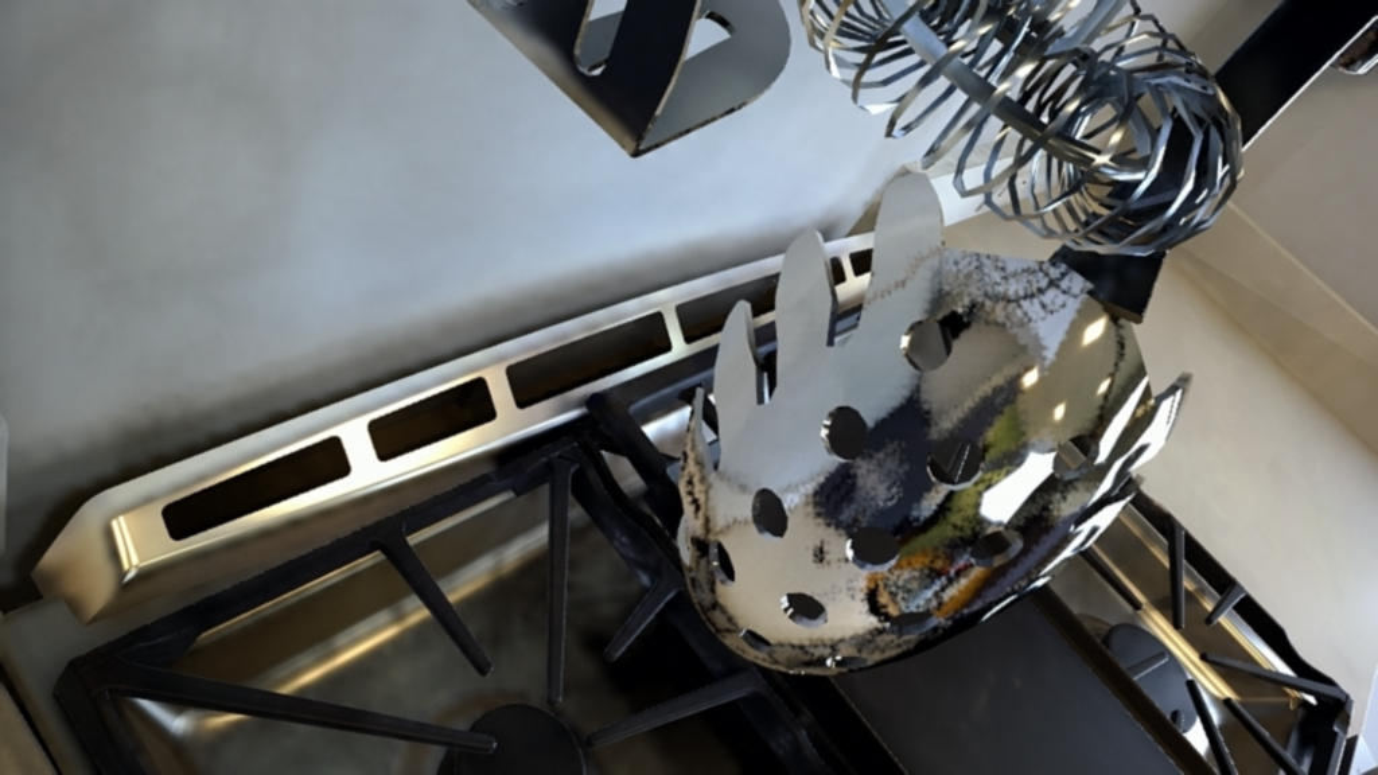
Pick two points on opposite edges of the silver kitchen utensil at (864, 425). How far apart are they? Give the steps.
Physical size ≈ 5.7 cm
Opposite edges: (714, 378), (1124, 508)
Size in the image = √((1124 - 714)² + (508 - 378)²) = 430 px
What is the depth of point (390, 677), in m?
0.512
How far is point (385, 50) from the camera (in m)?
0.374
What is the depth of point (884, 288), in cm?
11.7
